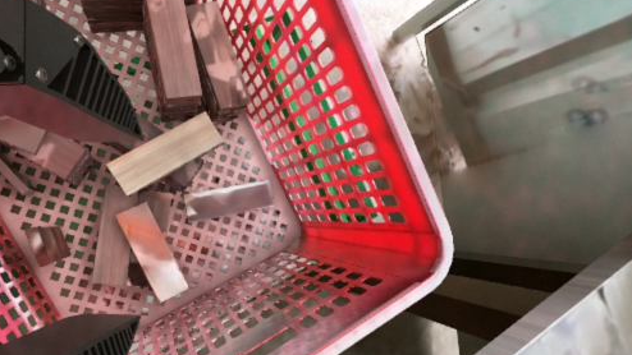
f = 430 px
With depth held fixed, what translation aligns the gripper with the spot at (363, 193)? -> 107 mm right / 34 mm up
With depth held fixed, what translation aligns the gripper with the red crate at pixel (412, 268)? -> 154 mm right / 46 mm down
With depth held fixed, what translation aligns the gripper with the spot at (418, 212)? -> 158 mm right / 11 mm up
With depth held fixed, what translation aligns the gripper with the spot at (402, 293)? -> 139 mm right / 64 mm down
how far is the red crate at pixel (412, 268) in front of gripper along the direction its pointing -> 274 mm
